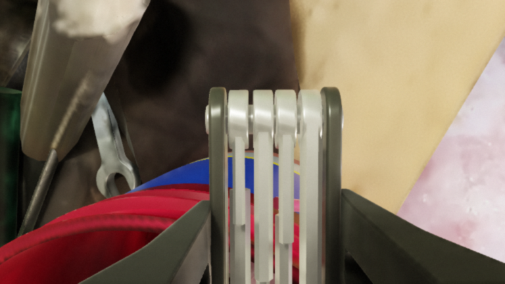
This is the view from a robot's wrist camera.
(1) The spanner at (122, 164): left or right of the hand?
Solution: Left
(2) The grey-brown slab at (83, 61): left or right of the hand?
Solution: Left
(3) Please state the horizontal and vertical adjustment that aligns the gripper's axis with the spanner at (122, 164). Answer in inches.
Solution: Left by 4.0 in, down by 4.4 in
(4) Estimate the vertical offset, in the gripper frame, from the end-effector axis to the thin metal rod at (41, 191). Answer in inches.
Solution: Down by 5.4 in
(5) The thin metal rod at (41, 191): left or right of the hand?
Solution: Left
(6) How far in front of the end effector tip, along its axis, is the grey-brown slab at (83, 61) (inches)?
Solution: About 6.3 in
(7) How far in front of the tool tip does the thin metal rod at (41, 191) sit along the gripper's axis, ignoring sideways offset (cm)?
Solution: About 22.0 cm
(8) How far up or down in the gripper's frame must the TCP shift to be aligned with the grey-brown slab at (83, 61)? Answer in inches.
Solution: Down by 0.5 in
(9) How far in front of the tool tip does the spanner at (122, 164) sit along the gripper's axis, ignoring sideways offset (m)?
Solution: About 0.219 m
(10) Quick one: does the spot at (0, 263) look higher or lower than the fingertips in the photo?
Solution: Lower
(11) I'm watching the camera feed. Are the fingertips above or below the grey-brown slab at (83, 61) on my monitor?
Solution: Below
